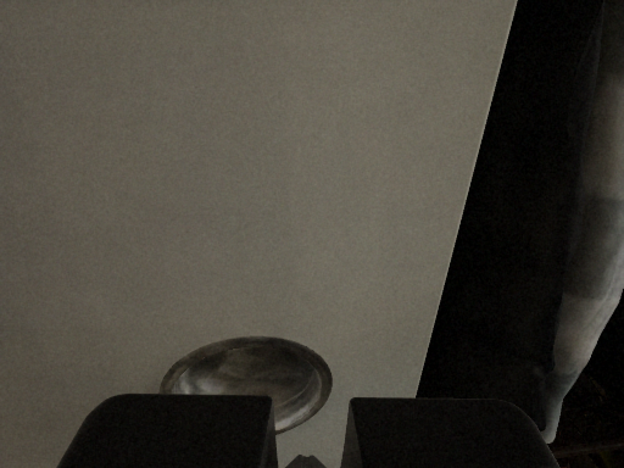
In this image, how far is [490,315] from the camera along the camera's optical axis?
20.6 cm

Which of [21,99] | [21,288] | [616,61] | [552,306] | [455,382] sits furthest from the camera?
[455,382]

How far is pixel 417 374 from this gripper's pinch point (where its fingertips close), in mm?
58

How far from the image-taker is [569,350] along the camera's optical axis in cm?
21.6

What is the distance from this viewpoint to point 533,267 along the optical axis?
183mm

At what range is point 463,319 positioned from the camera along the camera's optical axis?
22.0 cm

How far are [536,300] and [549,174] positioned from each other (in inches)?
2.16

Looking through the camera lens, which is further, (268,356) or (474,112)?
(268,356)

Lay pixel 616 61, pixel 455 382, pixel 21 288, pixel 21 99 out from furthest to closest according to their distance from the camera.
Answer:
pixel 455 382 > pixel 616 61 > pixel 21 288 > pixel 21 99

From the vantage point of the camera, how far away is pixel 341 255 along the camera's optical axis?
140mm

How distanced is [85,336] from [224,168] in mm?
74

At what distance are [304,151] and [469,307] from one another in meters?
0.13

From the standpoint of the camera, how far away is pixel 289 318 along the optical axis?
6.03 inches

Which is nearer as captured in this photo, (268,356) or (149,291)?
(149,291)

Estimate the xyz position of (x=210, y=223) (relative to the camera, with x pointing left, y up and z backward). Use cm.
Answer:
(2.8, 0.3, -12.6)

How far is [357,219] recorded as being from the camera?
133 millimetres

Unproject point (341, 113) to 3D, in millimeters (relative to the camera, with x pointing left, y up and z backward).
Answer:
(-7, 29, -112)

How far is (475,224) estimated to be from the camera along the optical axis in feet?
0.64

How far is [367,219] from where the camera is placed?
13.3 centimetres

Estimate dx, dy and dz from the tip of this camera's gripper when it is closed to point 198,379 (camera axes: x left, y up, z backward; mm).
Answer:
(41, 21, -25)

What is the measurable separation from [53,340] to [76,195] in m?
0.06

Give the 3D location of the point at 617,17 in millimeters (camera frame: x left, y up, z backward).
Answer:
(-108, 76, -163)

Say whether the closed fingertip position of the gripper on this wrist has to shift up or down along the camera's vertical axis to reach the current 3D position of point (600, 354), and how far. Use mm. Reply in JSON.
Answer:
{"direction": "down", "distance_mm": 103}

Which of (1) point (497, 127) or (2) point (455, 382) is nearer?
(1) point (497, 127)

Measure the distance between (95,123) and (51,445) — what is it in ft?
0.45

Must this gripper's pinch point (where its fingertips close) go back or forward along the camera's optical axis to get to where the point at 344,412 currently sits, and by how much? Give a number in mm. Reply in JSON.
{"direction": "forward", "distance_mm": 40}

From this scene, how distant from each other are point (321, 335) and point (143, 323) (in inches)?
2.31
